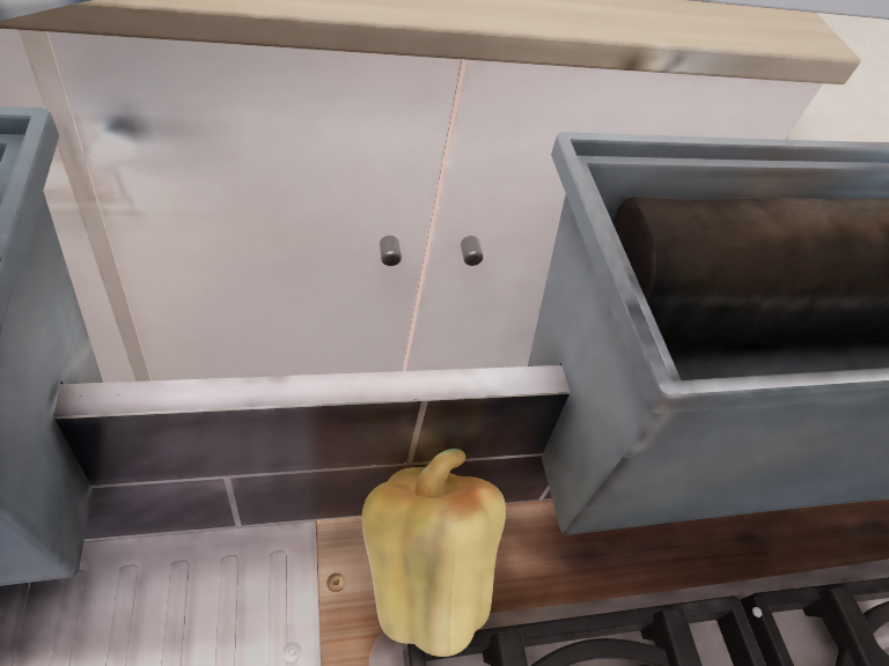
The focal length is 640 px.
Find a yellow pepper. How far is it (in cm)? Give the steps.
Position in the image: (428, 548)
Edge pixels: (412, 643), (444, 450)
Span in pixels = sqrt((444 - 412)^2 + (643 - 450)^2) = 196 px
Physical span: about 6.5 cm
Distance from the camera = focal length * physical span / span in pixels = 640 * 6.5 / 196 = 21.2 cm
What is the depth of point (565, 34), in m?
0.43
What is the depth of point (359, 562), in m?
0.27
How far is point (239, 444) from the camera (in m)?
0.21
